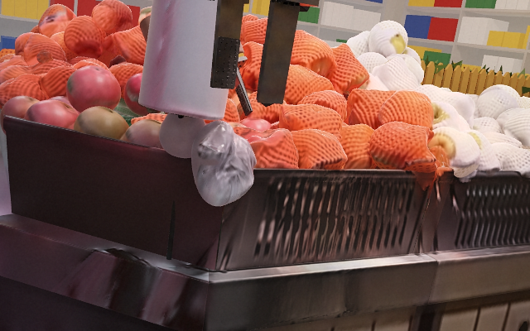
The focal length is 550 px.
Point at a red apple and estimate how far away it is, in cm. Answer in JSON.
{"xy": [89, 79], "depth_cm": 85.7}
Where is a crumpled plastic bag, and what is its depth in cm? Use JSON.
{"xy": [228, 177], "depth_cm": 71.5}
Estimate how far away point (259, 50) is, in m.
1.05
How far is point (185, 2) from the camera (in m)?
0.64
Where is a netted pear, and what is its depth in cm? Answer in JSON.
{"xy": [390, 43], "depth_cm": 128.3}
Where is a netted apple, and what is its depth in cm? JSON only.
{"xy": [309, 148], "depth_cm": 83.4}
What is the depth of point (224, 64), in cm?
54.9
